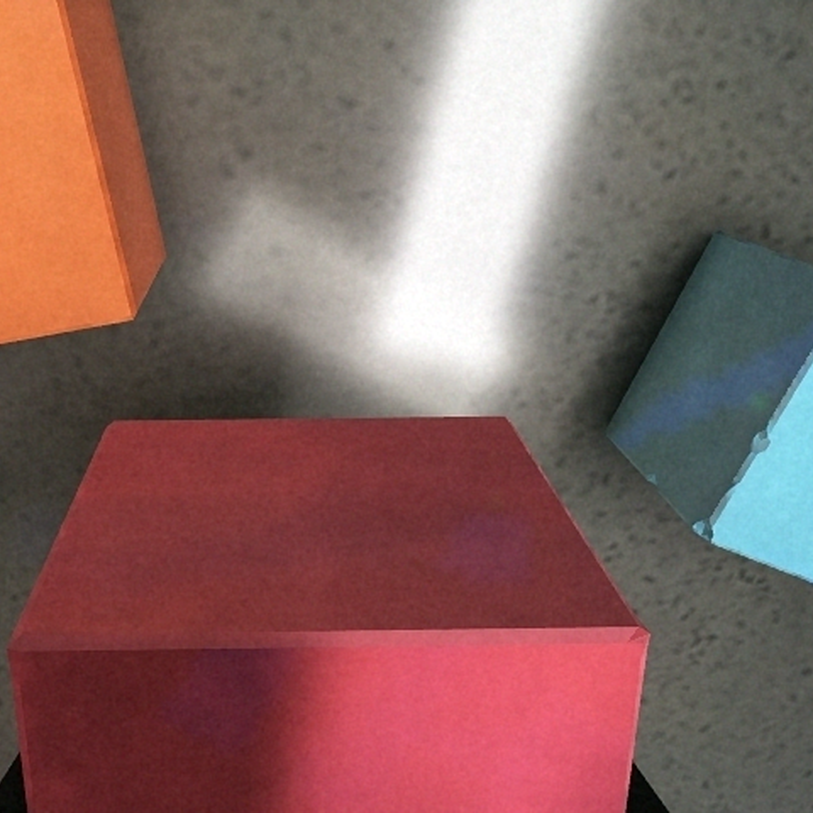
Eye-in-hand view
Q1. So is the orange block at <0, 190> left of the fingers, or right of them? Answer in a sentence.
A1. Relative to my fingers, the orange block at <0, 190> is on my left.

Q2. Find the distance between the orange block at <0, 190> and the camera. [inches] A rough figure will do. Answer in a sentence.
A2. The distance between the camera and the orange block at <0, 190> comes out to 7 in.

